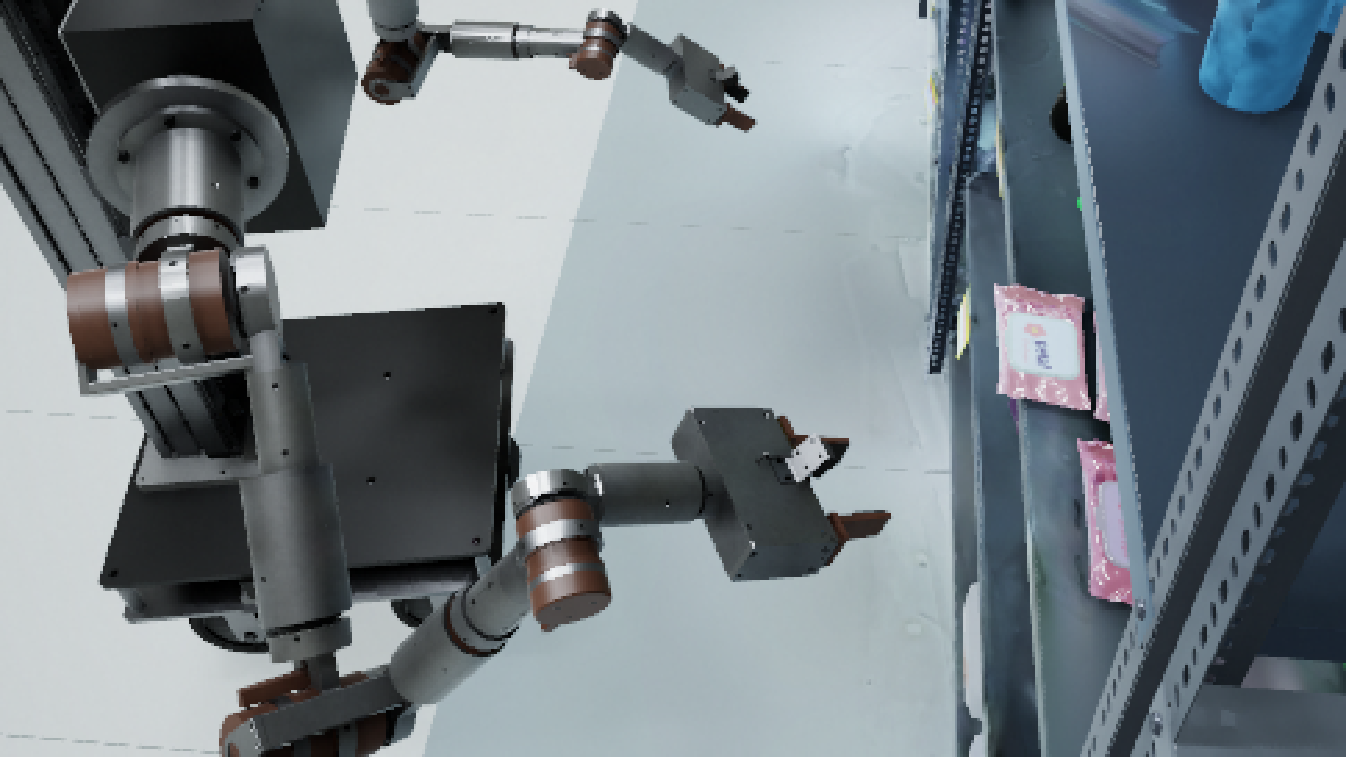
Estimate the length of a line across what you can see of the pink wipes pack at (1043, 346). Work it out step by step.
Physical span: about 8.2 cm
Edge pixels: (999, 349), (1081, 344)
Apparent span = sqrt((1081 - 999)^2 + (349 - 344)^2) = 82 px
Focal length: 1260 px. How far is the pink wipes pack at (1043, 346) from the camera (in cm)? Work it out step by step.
Depth = focal length * physical span / apparent span = 1260 * 8.2 / 82 = 126.0 cm
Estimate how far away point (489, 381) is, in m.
1.923
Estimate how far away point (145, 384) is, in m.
1.030
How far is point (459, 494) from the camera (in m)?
1.777
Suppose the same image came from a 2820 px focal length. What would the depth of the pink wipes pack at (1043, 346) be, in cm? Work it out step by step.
Depth = focal length * physical span / apparent span = 2820 * 8.2 / 82 = 282.0 cm
